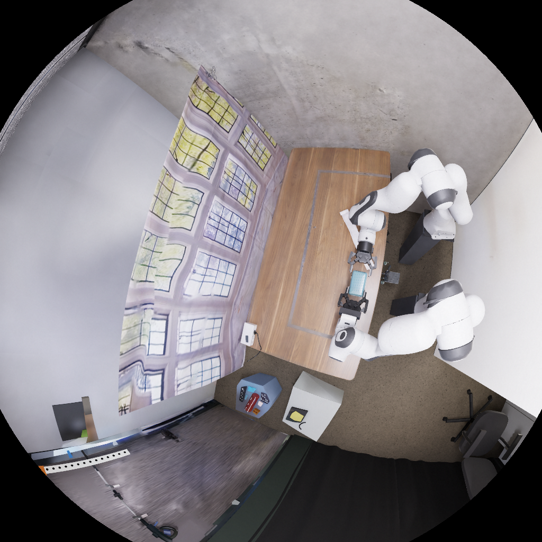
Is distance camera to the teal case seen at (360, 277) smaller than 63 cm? No
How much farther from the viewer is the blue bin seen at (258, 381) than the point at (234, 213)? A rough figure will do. 83 cm
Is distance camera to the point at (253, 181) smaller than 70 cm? No
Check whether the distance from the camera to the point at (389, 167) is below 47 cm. No
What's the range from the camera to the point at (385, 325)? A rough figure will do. 51 cm
